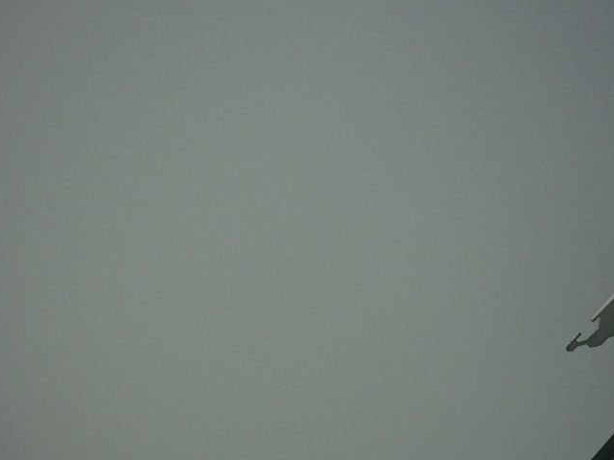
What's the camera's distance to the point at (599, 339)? 109.0 cm
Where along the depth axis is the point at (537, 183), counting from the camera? 100.8 cm
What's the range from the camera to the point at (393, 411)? 103.4 cm
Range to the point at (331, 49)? 89.6 cm
